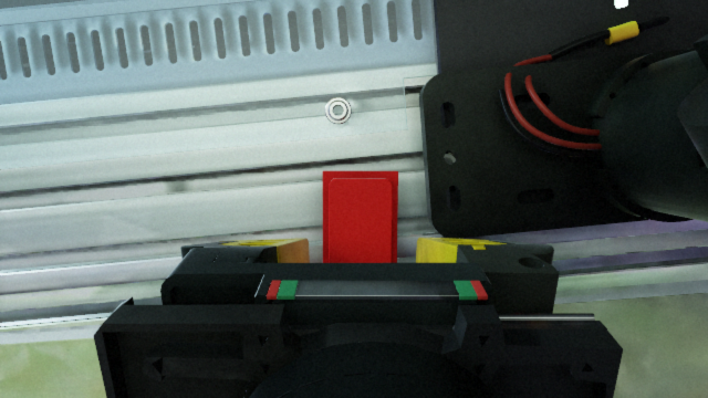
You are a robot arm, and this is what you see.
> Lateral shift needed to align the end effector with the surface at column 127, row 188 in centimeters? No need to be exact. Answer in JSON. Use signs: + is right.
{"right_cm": -11}
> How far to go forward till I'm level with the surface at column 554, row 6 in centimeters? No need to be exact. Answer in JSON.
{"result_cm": 4}
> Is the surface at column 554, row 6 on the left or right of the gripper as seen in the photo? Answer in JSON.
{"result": "right"}
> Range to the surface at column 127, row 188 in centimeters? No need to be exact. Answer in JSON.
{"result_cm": 22}
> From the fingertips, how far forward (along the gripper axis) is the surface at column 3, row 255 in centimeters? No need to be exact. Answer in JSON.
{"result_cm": 2}
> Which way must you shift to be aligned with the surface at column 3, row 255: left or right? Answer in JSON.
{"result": "left"}
